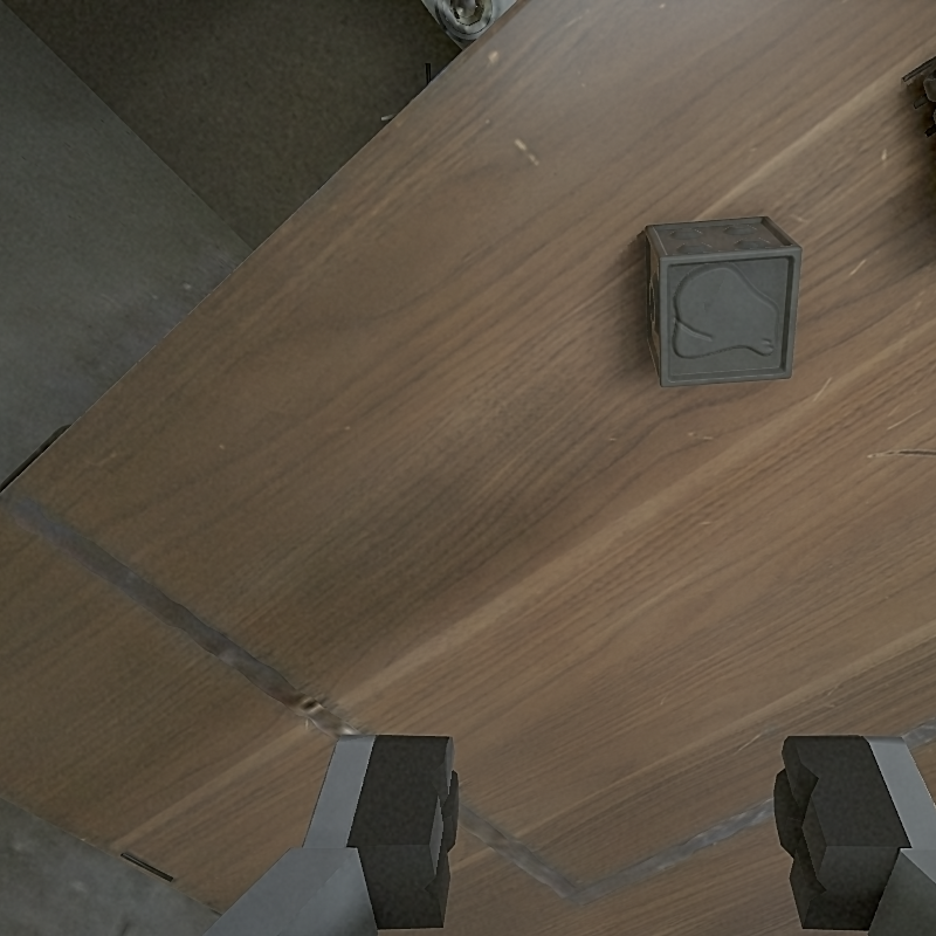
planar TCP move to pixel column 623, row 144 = Right by 0.01 m, up by 0.04 m
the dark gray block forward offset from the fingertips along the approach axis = 0.21 m
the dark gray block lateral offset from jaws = Right by 0.05 m
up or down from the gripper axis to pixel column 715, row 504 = Down
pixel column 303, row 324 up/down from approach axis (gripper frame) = Down by 0.03 m
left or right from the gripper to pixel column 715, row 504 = Right
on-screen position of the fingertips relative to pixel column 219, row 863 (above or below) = Above
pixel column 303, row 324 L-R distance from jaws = Left by 0.13 m
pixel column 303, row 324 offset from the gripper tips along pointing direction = 0.26 m
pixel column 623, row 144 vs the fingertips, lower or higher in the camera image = Higher
